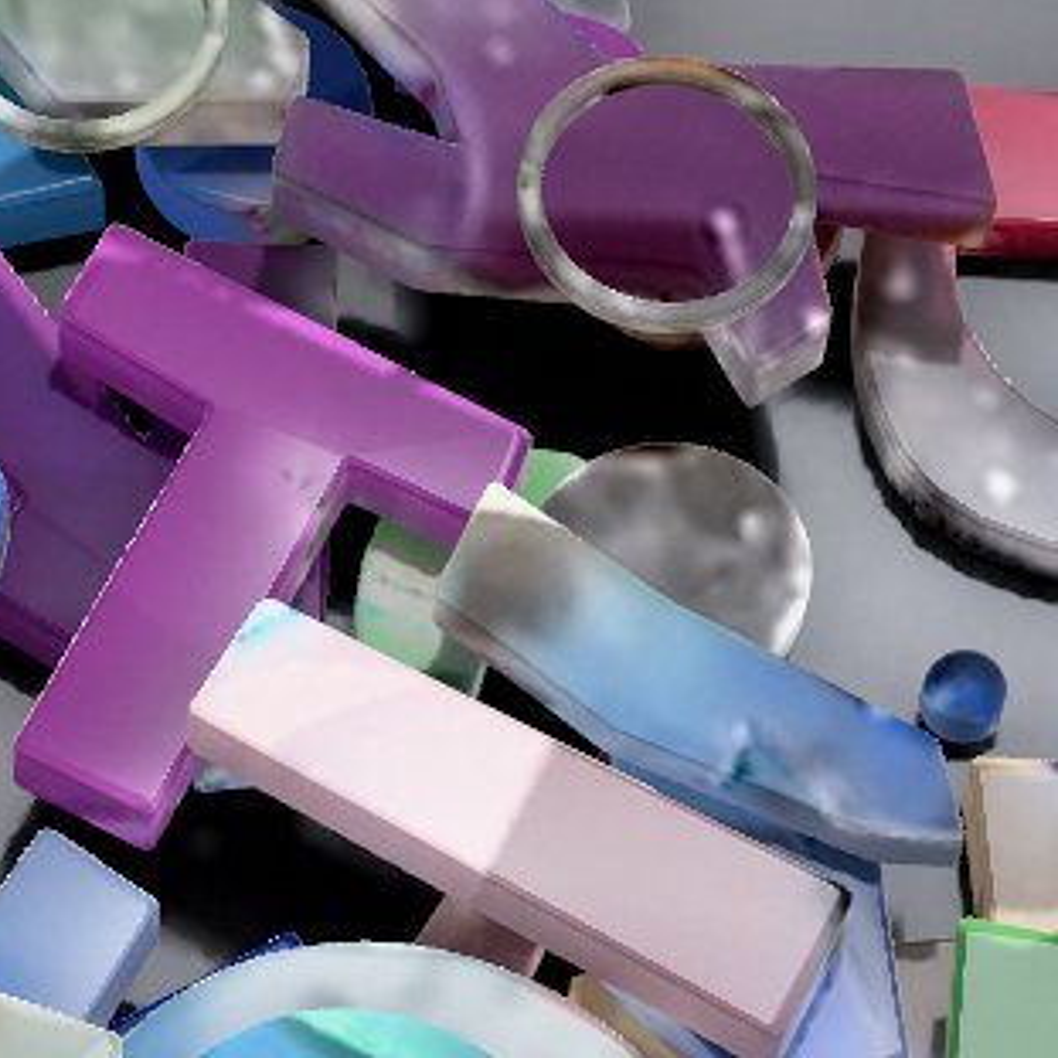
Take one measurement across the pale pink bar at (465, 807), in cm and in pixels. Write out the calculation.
True size ≈ 5.4 cm
Edge pixels: (207, 678), (819, 984)
Size in the image = √((819 − 207)² + (984 − 678)²) = 684 px
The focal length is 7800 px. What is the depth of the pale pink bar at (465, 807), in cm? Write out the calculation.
Distance from the camera = focal length × true size ÷ size in the image = 7800 × 5.4 ÷ 684 = 61.6 cm
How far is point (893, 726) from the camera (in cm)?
62.6
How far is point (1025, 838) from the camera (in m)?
0.637
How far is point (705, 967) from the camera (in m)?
0.615
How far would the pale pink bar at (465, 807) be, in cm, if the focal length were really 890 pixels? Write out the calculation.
Distance from the camera = focal length × true size ÷ size in the image = 890 × 5.4 ÷ 684 = 7.0 cm
